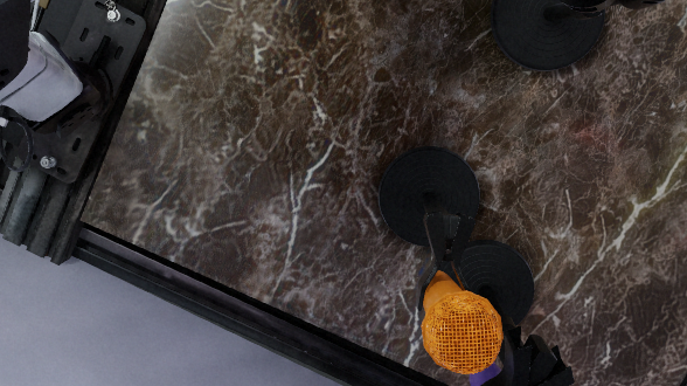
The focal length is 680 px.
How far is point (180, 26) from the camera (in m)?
0.73
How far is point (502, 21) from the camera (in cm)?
70.2
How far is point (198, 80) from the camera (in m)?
0.74
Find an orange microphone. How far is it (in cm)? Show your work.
Position in the image: (457, 332)
Edge pixels: (436, 363), (478, 294)
Span in pixels = √((478 - 436)² + (363 - 294)²) = 81 px
Real span ≈ 5.0 cm
Depth = focal length × real span / span in pixels = 680 × 5.0 / 81 = 42.0 cm
